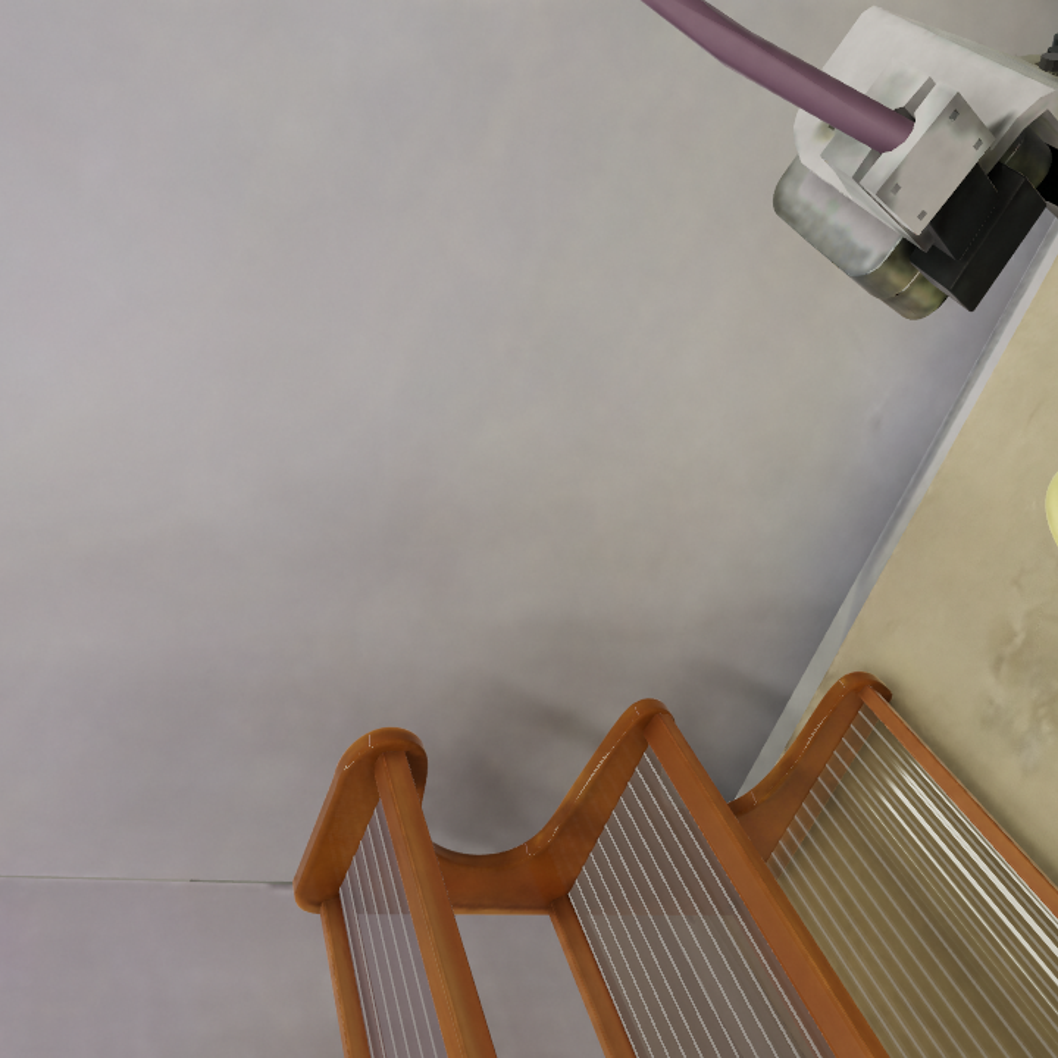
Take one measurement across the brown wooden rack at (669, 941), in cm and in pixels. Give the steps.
True span: about 36.7 cm
Edge pixels: (298, 864), (1037, 864)
Span in pixels = 1037 - 298 = 739 px
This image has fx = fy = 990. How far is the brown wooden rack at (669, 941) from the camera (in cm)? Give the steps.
Distance = focal length * true span / span in pixels = 990 * 36.7 / 739 = 49.2 cm
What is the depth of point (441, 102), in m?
0.461
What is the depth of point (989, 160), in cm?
17.6
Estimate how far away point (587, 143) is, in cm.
49.9
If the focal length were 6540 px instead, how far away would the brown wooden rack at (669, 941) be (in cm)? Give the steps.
Distance = focal length * true span / span in pixels = 6540 * 36.7 / 739 = 324.8 cm
